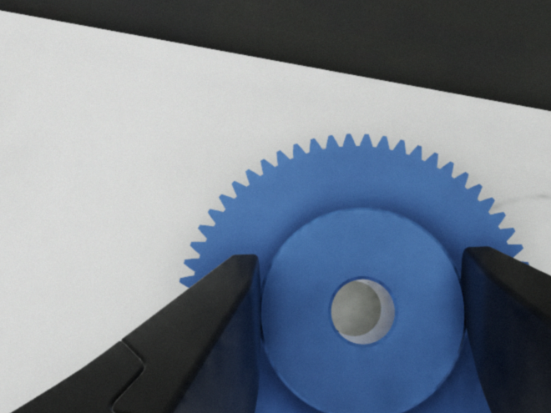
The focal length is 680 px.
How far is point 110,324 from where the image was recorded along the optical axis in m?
0.156

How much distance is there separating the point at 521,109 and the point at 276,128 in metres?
0.058

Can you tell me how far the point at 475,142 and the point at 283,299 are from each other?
0.073 meters

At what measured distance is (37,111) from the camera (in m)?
0.163

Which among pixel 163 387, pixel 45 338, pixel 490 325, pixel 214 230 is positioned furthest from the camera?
pixel 45 338

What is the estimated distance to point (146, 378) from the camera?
0.068 m

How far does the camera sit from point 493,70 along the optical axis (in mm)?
165

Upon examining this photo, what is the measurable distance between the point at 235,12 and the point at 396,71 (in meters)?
0.043

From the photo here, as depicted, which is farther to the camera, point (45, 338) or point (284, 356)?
point (45, 338)

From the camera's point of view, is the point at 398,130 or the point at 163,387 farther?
the point at 398,130

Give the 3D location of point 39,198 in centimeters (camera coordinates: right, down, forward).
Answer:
(-5.3, -0.2, 16.0)

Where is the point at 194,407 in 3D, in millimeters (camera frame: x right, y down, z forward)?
(-8, 20, 68)

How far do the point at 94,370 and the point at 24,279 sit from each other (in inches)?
3.76

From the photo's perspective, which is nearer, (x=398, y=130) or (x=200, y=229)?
(x=200, y=229)

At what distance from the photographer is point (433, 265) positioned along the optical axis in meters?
0.108

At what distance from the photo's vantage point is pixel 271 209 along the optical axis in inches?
4.74

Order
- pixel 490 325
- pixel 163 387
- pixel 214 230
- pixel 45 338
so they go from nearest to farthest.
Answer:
pixel 163 387
pixel 490 325
pixel 214 230
pixel 45 338

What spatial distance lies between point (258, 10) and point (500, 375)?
112 millimetres

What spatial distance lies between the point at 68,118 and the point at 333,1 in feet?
0.229

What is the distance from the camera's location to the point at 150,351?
0.074 metres

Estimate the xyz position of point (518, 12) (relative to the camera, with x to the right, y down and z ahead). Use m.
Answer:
(0.061, -0.049, 0.167)

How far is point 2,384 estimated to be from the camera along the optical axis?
155 millimetres

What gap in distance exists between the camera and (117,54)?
163 mm
